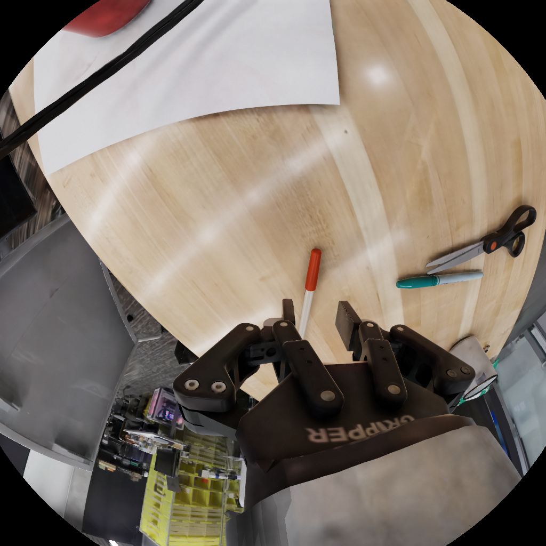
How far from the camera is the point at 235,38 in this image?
8.9cm

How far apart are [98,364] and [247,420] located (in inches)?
60.78

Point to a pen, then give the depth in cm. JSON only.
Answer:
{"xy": [304, 310], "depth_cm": 22.4}

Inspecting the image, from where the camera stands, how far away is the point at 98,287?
105.4 cm

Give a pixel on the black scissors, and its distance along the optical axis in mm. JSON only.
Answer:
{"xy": [504, 240], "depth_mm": 156}

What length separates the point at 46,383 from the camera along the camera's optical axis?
0.558 meters

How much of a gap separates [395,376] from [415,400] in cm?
1.4

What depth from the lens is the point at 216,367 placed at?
81 mm

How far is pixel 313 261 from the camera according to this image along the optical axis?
0.616ft

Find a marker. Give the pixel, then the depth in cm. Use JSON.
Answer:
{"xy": [447, 279], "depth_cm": 19.6}

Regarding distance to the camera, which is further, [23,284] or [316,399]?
[23,284]

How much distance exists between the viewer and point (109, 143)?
13.1 cm

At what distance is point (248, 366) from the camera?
4.52 inches

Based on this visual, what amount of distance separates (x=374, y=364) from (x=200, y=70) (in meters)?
0.203

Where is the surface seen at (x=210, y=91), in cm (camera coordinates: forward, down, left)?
(11.4, -12.5, 4.3)

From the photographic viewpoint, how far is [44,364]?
0.575 m

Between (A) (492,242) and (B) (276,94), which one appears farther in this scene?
(A) (492,242)

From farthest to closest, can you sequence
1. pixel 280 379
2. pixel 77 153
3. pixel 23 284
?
pixel 23 284
pixel 77 153
pixel 280 379

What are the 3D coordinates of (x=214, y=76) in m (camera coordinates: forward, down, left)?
(0.107, -0.135, 0.040)

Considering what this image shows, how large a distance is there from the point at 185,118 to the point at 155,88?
39mm
